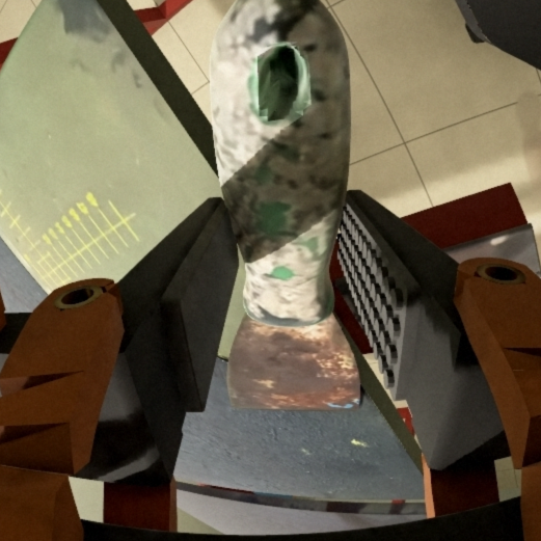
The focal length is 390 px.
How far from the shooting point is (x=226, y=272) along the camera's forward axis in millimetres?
91

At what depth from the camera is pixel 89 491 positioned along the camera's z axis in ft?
4.734

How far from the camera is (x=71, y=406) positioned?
23mm

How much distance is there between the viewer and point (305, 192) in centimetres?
8.7

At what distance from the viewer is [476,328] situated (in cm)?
3.2

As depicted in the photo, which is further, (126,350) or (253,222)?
(253,222)

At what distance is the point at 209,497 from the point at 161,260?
1.690 feet

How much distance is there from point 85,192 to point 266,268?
0.368 ft

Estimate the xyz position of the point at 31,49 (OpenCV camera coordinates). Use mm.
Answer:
(-104, -94, 126)

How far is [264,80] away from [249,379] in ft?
0.465

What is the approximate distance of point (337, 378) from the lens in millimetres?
174

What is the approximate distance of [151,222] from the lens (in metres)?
0.166

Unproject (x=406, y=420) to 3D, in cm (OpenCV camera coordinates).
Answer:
(60.0, 66.7, 156.6)

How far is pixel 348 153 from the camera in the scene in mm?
85

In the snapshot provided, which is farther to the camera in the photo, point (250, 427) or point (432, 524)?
point (250, 427)

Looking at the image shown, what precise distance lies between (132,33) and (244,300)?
0.350 ft

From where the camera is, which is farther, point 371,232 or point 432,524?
point 371,232
